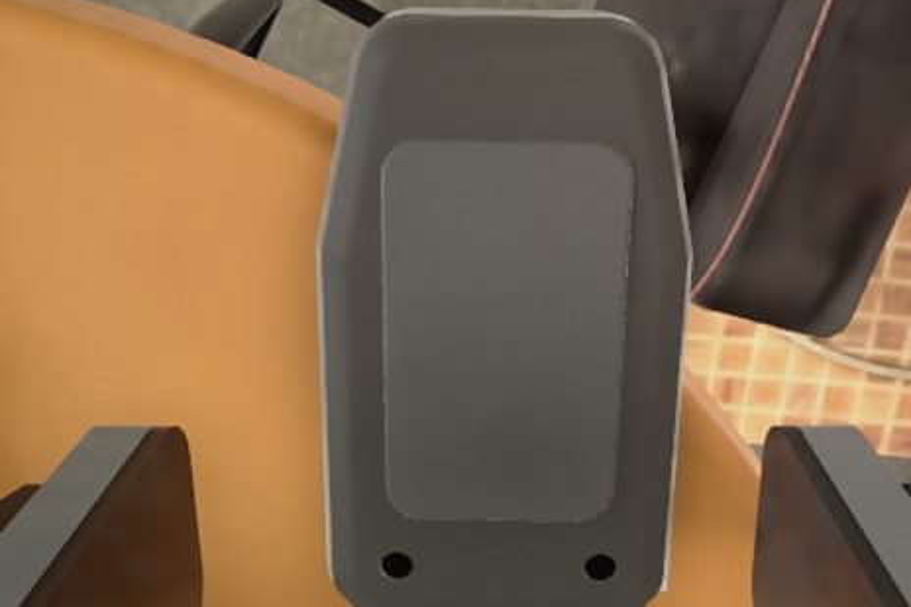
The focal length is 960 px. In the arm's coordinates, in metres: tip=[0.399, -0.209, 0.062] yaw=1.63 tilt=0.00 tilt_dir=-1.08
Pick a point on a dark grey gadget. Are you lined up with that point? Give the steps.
Dark grey gadget: pixel (485, 340)
Spot straight below the gripper: (479, 449)
Gap right in the image ≈ 0.001 m
Gap up in the image ≈ 0.012 m
Image right, in the arm's axes = (cos(yaw), sin(yaw)) = (cos(1.63), sin(1.63)) = (-0.059, 0.998)
Image up, in the arm's axes = (-sin(yaw), cos(yaw)) = (-0.998, -0.059)
Move = gap right × image right + gap up × image up = 0.001 × (-0.059, 0.998) + 0.012 × (-0.998, -0.059) = (-0.012, 0.000) m
Goal = tip + move = (0.399, -0.209) + (-0.012, 0.000) = (0.387, -0.209) m
Length of the move = √((-0.012)² + 0.000²) = 0.012 m
Lined up (within 0.02 m)? 0.012 < 0.02, so yes
